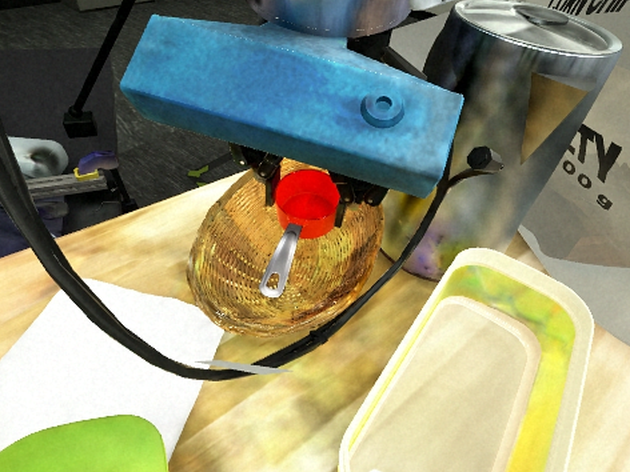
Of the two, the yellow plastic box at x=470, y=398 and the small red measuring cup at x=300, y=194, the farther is the small red measuring cup.
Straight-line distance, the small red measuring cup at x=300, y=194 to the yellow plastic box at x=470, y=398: 24.1 cm.
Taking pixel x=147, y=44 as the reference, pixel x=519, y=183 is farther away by 13.9 cm.
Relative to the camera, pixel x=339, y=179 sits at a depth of 27.0 cm.
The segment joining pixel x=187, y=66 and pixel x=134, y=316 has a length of 23.8 cm.
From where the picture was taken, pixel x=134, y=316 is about 30.6 cm away.
